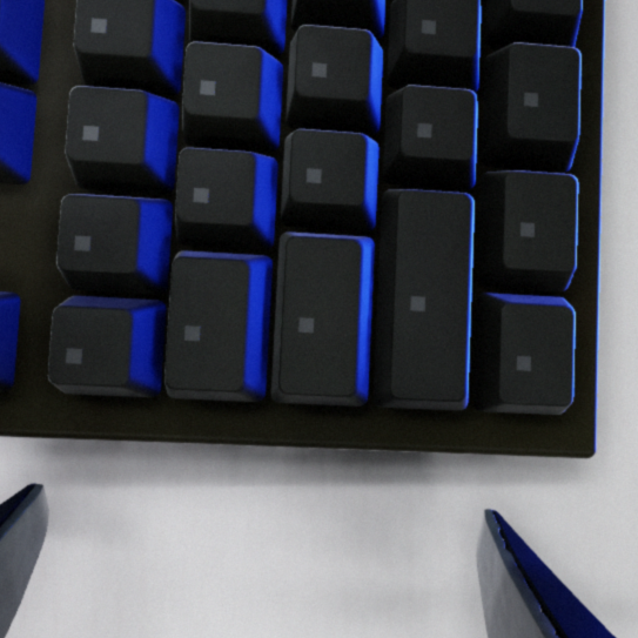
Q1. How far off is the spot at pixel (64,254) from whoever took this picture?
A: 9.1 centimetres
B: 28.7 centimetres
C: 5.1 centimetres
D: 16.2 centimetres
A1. A

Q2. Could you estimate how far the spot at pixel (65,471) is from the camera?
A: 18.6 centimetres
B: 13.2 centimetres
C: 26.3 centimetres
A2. B

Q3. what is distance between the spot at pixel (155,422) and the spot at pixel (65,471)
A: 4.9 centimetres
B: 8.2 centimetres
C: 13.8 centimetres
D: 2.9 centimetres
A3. A

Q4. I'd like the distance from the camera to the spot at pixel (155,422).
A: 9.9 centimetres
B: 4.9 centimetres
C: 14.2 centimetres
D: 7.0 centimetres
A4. A

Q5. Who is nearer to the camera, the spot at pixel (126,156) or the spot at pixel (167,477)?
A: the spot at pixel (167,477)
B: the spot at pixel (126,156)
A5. B

